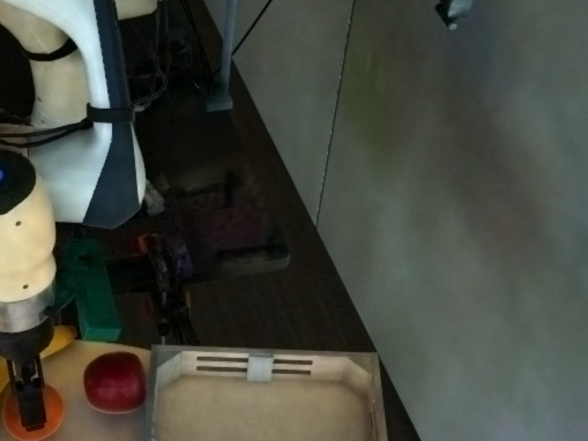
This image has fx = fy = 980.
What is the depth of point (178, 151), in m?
1.611
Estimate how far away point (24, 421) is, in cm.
105.5
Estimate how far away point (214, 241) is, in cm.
147.1
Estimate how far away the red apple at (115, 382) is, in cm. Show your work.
Real size ≈ 7.5 cm
Endpoints: (83, 382), (146, 382)
Apparent size = 146 - 83 = 63 px
Depth = focal length × real size / apparent size = 980 × 7.5 / 63 = 116.7 cm
